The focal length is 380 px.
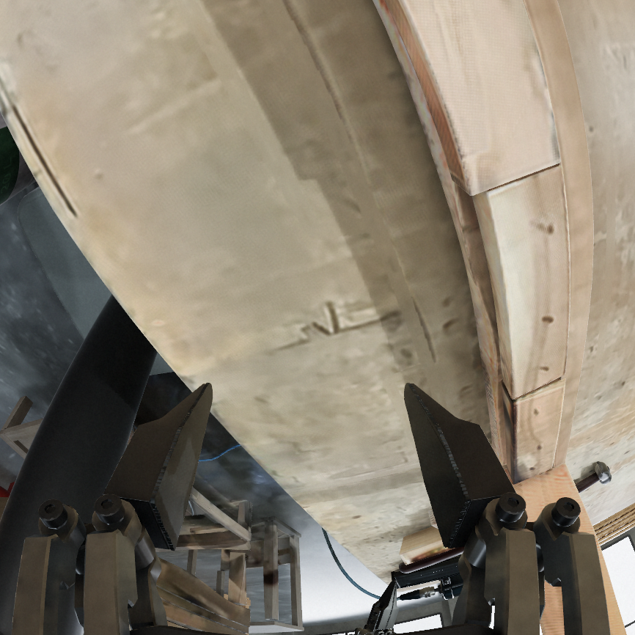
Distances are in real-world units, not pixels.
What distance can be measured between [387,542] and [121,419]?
0.441 meters

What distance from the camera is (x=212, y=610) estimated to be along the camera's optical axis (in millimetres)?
1146

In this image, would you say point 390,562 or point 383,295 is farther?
point 390,562

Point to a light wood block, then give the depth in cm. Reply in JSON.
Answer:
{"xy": [534, 337], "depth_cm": 21.0}

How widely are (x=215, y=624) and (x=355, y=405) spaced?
147.4 cm

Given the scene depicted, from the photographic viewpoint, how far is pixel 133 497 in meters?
0.071

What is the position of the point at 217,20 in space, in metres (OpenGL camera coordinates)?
(-0.046, 0.141, -0.140)

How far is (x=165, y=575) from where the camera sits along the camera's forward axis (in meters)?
1.001

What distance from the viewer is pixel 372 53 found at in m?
0.156

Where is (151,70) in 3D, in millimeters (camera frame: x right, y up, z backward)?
(-82, 123, -151)

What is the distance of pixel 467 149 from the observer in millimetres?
141

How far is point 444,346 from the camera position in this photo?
275 millimetres

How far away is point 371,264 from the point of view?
9.03 inches

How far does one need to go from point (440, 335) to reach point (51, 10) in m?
0.321

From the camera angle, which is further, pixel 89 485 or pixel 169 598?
pixel 169 598

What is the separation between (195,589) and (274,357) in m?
1.342

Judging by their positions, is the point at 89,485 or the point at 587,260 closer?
the point at 587,260

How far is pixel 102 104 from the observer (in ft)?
0.515
